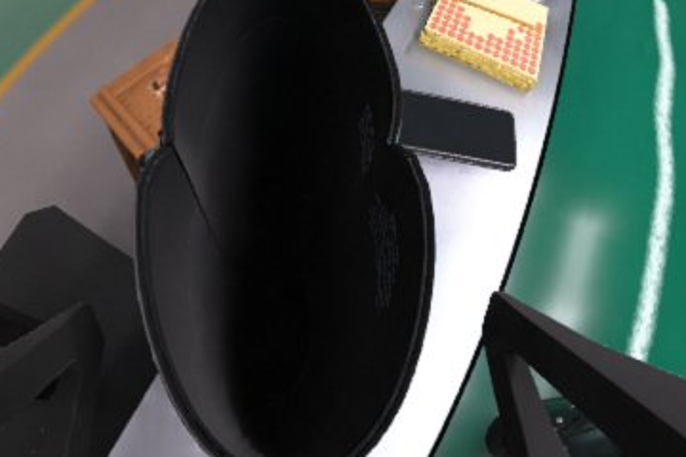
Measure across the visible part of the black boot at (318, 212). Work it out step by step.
Actual size ≈ 5.9 cm
Edges: (133, 212), (433, 212)
Size in the image = 433 − 133 = 300 px
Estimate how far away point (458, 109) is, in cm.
49.4
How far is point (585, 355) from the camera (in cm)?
6.8
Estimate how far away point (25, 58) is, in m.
1.56
